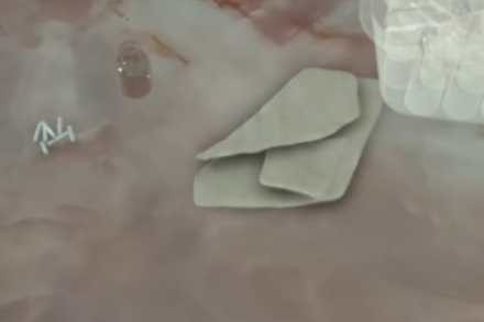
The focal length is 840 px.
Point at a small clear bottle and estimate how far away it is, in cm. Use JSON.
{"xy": [139, 69], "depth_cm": 47.6}
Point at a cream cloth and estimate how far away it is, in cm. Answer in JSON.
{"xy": [326, 144], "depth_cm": 47.3}
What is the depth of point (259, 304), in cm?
42.2
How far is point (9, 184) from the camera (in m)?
0.46
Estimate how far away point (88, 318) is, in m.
0.41
